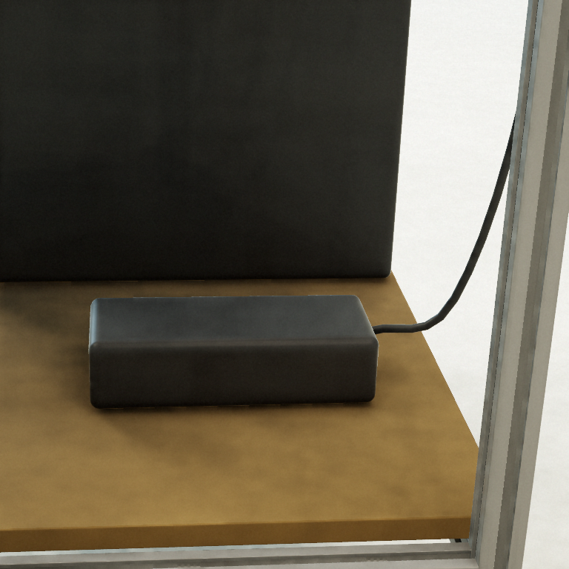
Input: What's the z-distance of the power supply brick at (127,335) from the camera? Reply in plain English.
Output: Its depth is about 610 mm.
Input: Which is closer to where the photo was taken from, the surface at (490,76) or the surface at (154,403)? Reply in plain English.
Output: The surface at (154,403) is the nearer one.
Input: How far away does the surface at (92,59) sit from the point where this was shot? Reply in plain English.
Output: That's 707 mm.
